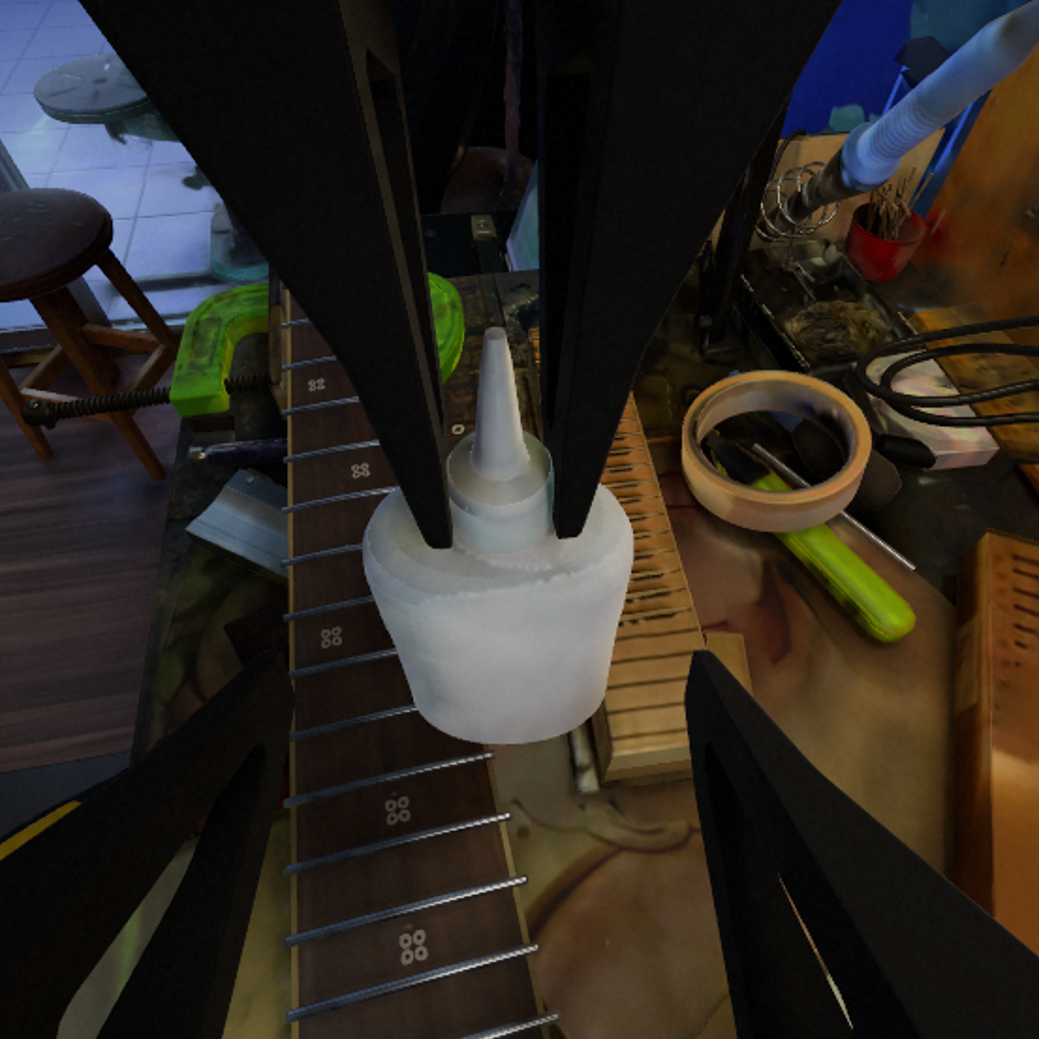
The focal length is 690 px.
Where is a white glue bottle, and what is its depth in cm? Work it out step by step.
Position in the image: (553, 639)
Opposite edges: (381, 616), (621, 612)
Apparent span = sqrt((621 - 381)**2 + (616 - 612)**2) = 240 px
Actual span ~ 4.1 cm
Distance = focal length * actual span / apparent span = 690 * 4.1 / 240 = 11.8 cm
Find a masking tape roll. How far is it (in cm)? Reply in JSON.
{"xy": [731, 403], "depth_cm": 39.5}
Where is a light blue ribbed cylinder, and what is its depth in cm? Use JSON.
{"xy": [876, 153], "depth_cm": 35.7}
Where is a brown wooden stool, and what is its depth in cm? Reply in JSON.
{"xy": [40, 235], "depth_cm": 118.1}
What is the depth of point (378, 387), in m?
0.07
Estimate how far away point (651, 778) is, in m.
0.29
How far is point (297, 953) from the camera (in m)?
0.16
